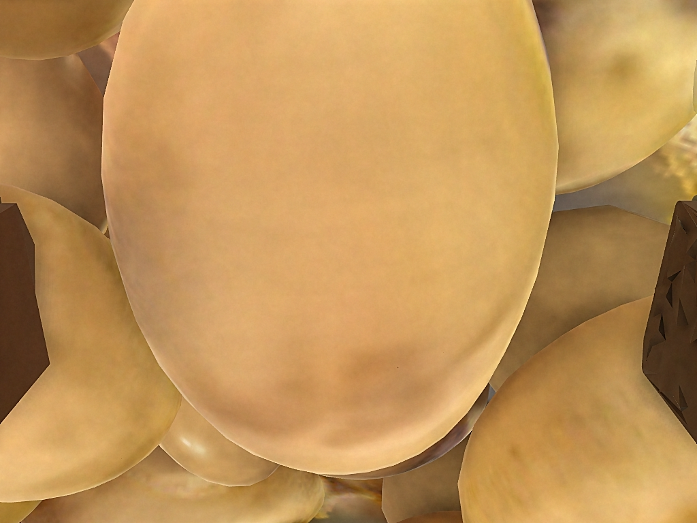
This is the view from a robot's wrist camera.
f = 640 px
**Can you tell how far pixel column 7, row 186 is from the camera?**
4.4 inches.

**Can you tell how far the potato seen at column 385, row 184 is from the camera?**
2.8 inches.

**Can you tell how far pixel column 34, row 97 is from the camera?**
5.5 inches.

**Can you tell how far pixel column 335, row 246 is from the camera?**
2.9 inches.

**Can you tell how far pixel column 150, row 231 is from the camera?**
3.1 inches.

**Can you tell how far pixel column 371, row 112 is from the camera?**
2.7 inches.

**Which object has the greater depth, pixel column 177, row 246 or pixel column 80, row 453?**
Pixel column 80, row 453.

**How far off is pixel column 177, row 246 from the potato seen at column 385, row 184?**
1.0 inches.

